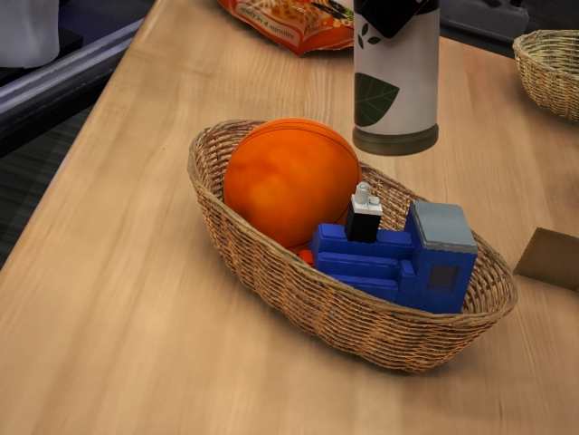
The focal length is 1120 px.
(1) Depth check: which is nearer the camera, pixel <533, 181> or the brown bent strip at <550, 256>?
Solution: The brown bent strip at <550, 256>.
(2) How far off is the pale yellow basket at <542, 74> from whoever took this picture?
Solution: 105.3 centimetres.
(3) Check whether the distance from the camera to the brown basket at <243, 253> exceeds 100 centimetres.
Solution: No.
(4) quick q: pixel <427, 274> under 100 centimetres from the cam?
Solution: Yes.
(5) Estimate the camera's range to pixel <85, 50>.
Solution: 112.0 centimetres.
